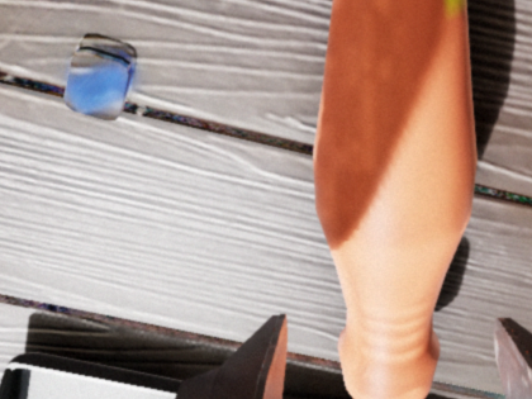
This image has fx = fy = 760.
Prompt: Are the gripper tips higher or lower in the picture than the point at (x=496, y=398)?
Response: higher

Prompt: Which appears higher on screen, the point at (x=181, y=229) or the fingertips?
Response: the point at (x=181, y=229)

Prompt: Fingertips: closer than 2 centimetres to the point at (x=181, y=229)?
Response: no

